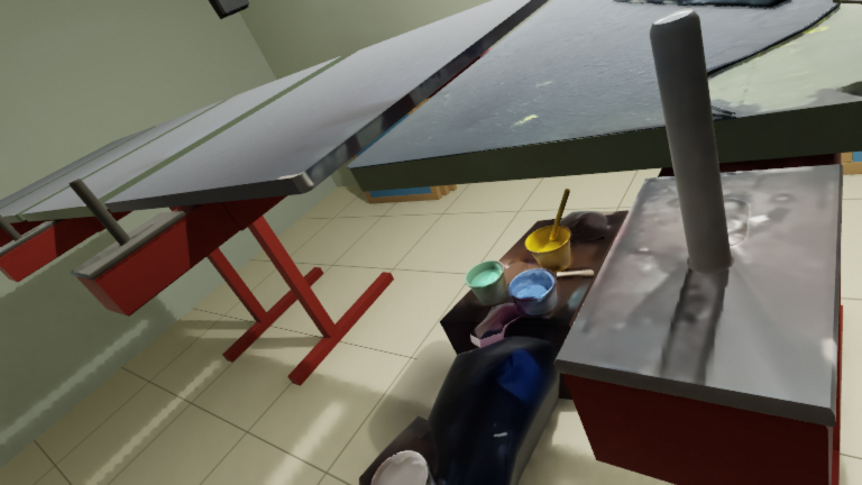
(1) Measure the width of the green paint cup near (x=483, y=273) from the image.
Solution: 8.8 cm.
(2) Can the hand, opened 20 cm, get around the blue paint cup near (x=538, y=281)?
Solution: Yes.
(3) Which is closest to the camera between the metal plate near (x=709, y=322) and the blue paint cup near (x=538, y=281)?
Solution: The metal plate.
